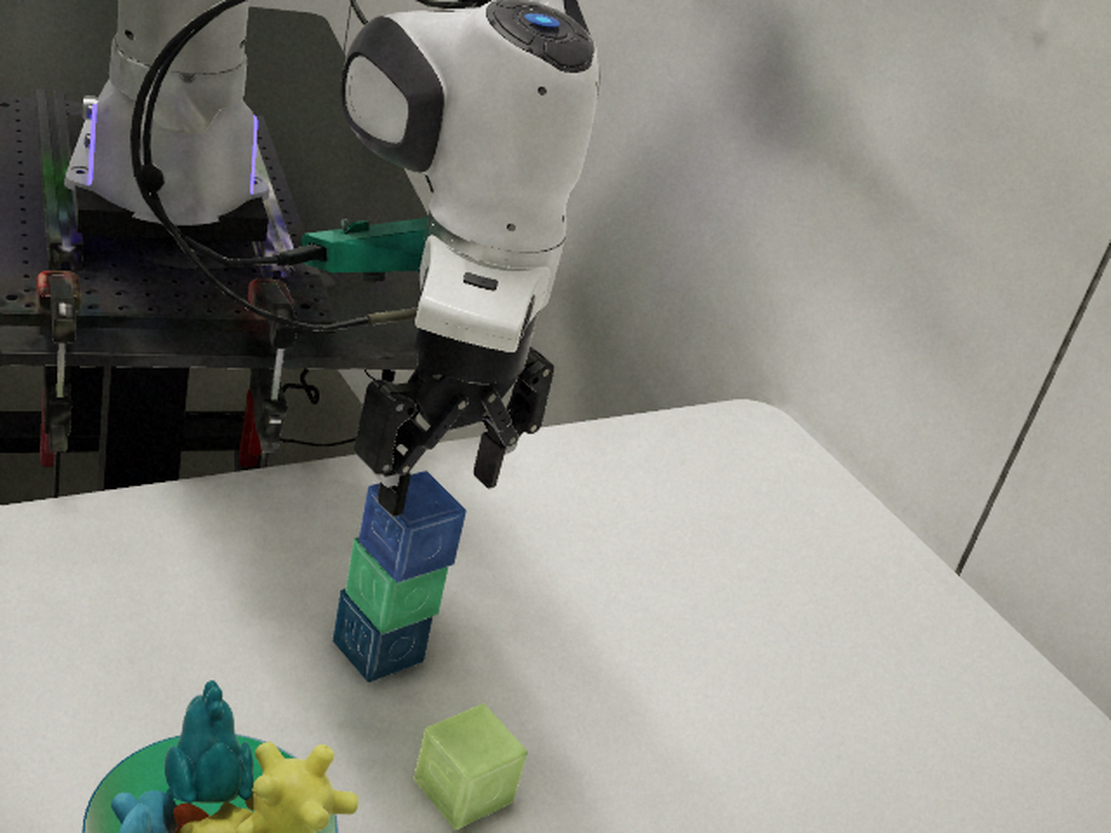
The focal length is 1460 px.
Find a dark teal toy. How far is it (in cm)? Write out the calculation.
Pixel: (216, 771)
Opposite edges: (209, 680), (209, 803)
Span in the image = 803 - 680 = 123 px
True span ~ 7.6 cm
Depth = focal length * true span / span in the image = 1460 * 7.6 / 123 = 90.2 cm
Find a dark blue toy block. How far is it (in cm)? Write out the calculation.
Pixel: (408, 649)
Opposite edges: (335, 628), (425, 657)
Span in the image = sqrt((425 - 335)**2 + (657 - 628)**2) = 95 px
True span ~ 7.4 cm
Depth = focal length * true span / span in the image = 1460 * 7.4 / 95 = 113.7 cm
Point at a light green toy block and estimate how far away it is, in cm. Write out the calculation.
Pixel: (464, 792)
Opposite edges: (436, 723), (504, 806)
Span in the image = sqrt((504 - 436)**2 + (806 - 723)**2) = 107 px
True span ~ 8.1 cm
Depth = focal length * true span / span in the image = 1460 * 8.1 / 107 = 110.5 cm
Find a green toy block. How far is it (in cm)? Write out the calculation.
Pixel: (407, 606)
Opposite edges: (347, 577), (438, 607)
Span in the image = sqrt((438 - 347)**2 + (607 - 577)**2) = 96 px
True span ~ 7.4 cm
Depth = focal length * true span / span in the image = 1460 * 7.4 / 96 = 112.5 cm
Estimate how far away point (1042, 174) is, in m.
1.29
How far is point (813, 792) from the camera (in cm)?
113.8
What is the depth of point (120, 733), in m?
1.04
